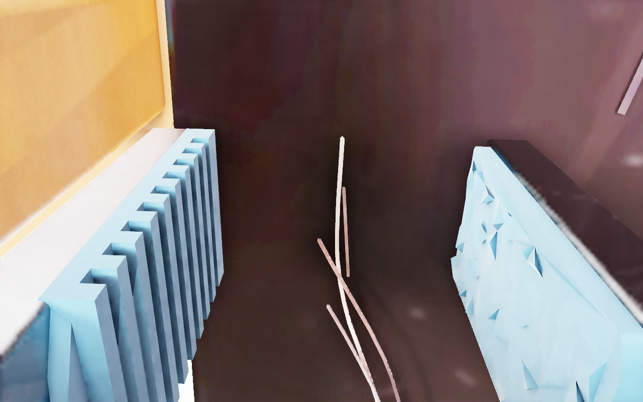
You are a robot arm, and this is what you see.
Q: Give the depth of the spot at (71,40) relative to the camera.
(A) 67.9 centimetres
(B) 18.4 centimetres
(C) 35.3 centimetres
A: C
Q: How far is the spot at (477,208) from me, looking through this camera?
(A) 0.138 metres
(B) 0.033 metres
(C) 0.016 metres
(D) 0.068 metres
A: D
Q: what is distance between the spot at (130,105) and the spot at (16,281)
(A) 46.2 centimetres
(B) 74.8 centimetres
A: A
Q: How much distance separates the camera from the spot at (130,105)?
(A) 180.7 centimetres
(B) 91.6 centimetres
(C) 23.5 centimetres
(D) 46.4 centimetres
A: D
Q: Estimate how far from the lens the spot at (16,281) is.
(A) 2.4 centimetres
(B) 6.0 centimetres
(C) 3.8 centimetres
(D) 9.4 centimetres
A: C
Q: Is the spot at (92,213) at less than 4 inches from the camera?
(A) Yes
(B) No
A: A
